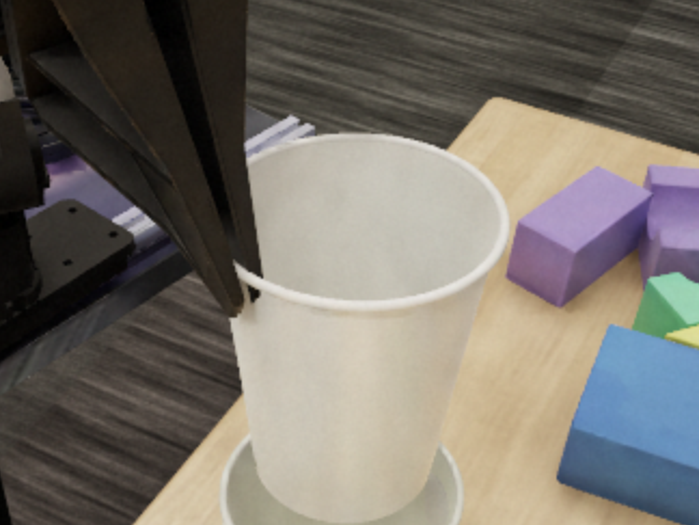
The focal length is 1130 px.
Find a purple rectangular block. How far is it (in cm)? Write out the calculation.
Pixel: (585, 208)
Edges: (515, 283), (639, 185)
Size in the image = √((639 − 515)² + (283 − 185)²) = 158 px
Real size ≈ 8.7 cm
Depth = focal length × real size / size in the image = 1130 × 8.7 / 158 = 62.2 cm
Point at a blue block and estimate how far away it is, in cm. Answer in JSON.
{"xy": [674, 400], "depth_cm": 50.4}
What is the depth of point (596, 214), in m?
0.603
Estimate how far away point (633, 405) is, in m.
0.502
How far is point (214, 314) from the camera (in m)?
2.075
